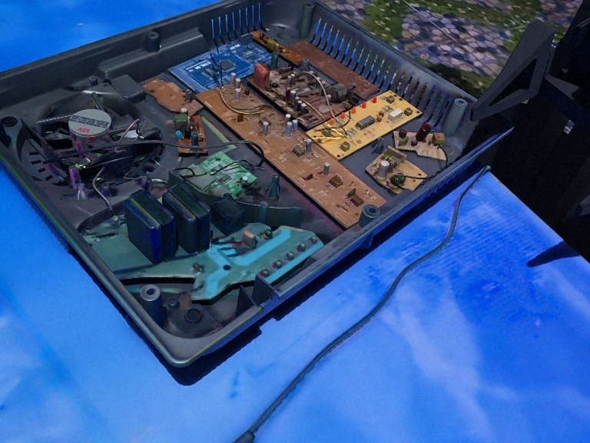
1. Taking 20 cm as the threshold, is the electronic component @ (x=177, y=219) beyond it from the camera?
Yes.
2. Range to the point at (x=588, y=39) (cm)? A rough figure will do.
Approx. 41 cm.
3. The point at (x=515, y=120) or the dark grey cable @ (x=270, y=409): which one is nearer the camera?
The dark grey cable @ (x=270, y=409).
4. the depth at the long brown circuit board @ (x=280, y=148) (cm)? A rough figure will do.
Approx. 48 cm.
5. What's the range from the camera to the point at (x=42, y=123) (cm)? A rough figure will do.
Approx. 44 cm.
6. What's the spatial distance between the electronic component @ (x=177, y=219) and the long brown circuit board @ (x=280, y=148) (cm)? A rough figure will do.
Approx. 14 cm.
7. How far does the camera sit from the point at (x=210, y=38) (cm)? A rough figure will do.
Approx. 58 cm.
